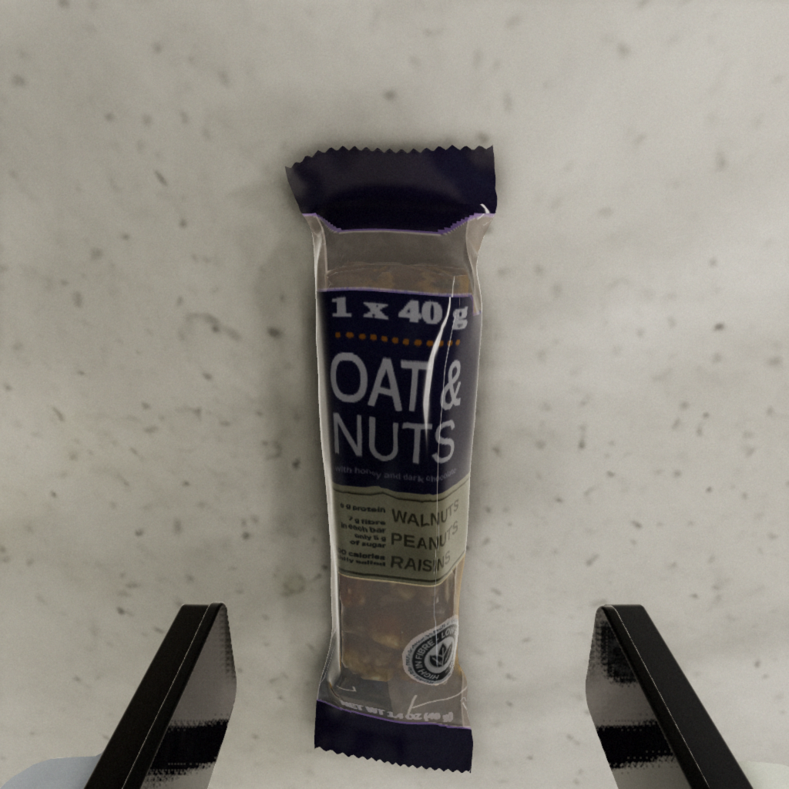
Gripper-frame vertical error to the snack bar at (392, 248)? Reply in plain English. The up/down move of the end effector in its own frame that lines it up with the snack bar at (392, 248) is 2.5 inches up.
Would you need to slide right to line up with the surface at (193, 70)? no
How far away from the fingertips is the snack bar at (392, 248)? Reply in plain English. From the end effector fingertips to the snack bar it is 2.8 inches.
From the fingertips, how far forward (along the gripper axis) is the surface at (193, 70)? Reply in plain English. Only counting the approach direction, the surface at (193, 70) is forward of the fingertip plane by 2.0 inches.
